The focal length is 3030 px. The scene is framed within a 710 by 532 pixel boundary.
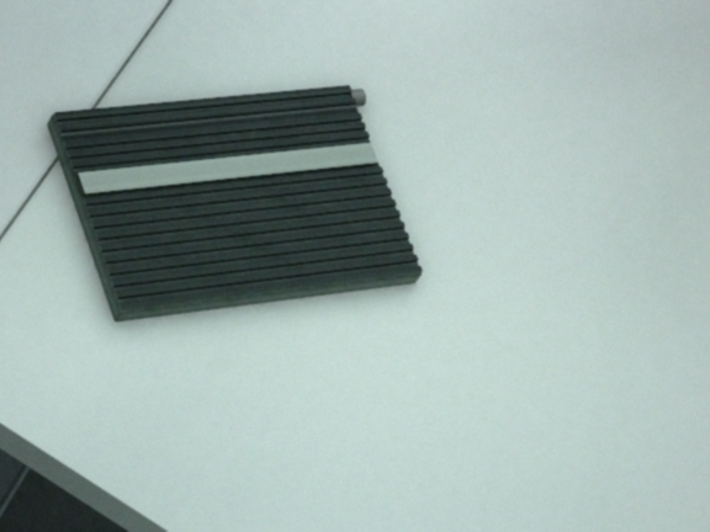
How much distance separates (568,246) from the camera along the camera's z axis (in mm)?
2079

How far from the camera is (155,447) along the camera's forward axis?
73.67 inches

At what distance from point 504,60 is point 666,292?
204 millimetres

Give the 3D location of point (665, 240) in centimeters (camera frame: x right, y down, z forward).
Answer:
(21.6, -1.8, 211.4)

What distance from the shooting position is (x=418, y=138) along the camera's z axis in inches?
81.85

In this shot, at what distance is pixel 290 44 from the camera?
2080mm

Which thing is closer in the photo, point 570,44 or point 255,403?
point 255,403

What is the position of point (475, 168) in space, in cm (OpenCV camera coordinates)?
(8.3, -6.7, 208.4)

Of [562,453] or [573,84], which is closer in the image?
[562,453]

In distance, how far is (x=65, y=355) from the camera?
188.2cm

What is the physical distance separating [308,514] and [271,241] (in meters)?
0.189

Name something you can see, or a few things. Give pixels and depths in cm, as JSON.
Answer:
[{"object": "dark ribbed slab", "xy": [295, 211], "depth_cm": 198.6}]

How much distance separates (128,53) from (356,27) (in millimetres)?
177

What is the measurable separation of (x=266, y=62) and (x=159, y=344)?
0.821 ft

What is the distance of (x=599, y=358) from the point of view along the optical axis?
80.22 inches

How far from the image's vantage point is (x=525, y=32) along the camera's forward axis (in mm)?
2167

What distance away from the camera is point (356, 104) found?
2060 mm
